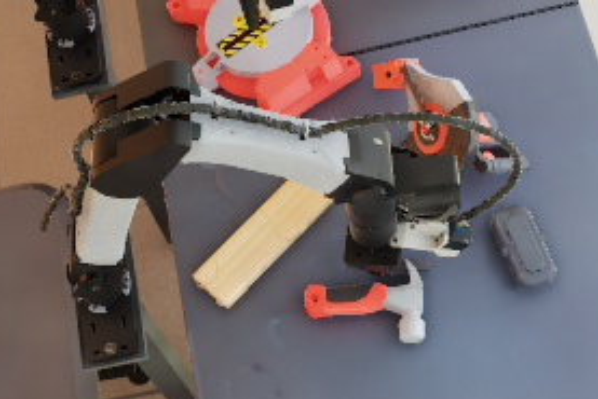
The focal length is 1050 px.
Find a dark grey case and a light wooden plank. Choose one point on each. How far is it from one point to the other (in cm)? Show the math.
Dark grey case: at (527, 244), depth ≈ 130.6 cm
Light wooden plank: at (234, 268), depth ≈ 135.3 cm
Difference across the image ≈ 37.0 cm
Depth difference = 135.3 − 130.6 = 4.7 cm
Straight-line distance = √(difference across the image² + depth difference²) = √(37.0² + 4.7²) = 37.3 cm
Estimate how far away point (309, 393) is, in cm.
129.9
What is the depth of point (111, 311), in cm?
135.4
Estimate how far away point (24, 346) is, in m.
1.665
